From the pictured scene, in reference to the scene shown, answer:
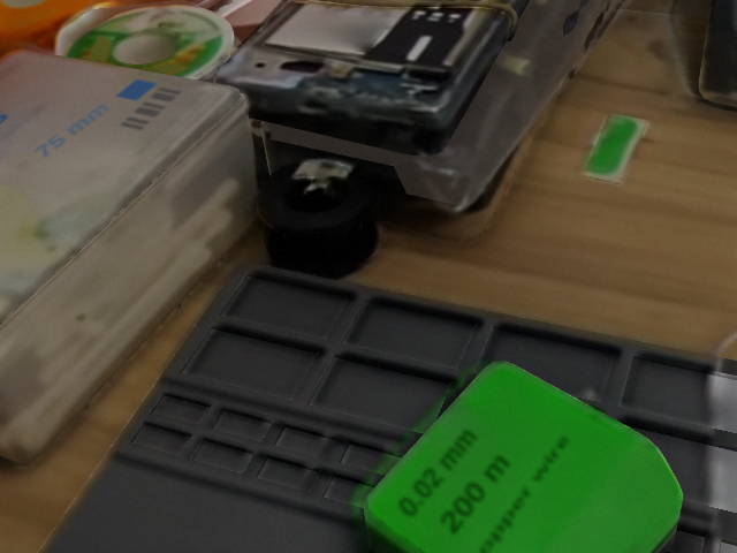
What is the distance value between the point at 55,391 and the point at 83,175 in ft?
0.17

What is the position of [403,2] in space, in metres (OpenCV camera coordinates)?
(0.011, -0.083, 0.306)

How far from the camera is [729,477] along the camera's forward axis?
21.1cm

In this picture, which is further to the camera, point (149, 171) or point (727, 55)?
point (727, 55)

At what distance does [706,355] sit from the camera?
0.23m

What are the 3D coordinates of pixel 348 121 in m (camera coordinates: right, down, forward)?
(-0.005, -0.040, 0.263)

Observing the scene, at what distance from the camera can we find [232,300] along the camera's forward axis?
0.863 feet

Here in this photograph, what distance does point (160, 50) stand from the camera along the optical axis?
0.33 metres

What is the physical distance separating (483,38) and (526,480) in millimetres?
144

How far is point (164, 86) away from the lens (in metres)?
0.27

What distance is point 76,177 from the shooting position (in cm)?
24.2

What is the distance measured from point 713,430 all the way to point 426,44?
0.13 meters

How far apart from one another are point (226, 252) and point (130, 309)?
0.131 feet

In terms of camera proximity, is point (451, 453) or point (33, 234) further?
point (33, 234)

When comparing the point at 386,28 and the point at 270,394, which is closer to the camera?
the point at 270,394

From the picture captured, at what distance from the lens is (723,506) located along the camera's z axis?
0.674 feet

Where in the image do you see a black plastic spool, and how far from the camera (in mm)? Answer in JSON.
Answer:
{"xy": [320, 207], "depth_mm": 285}

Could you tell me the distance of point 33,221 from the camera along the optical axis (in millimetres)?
230
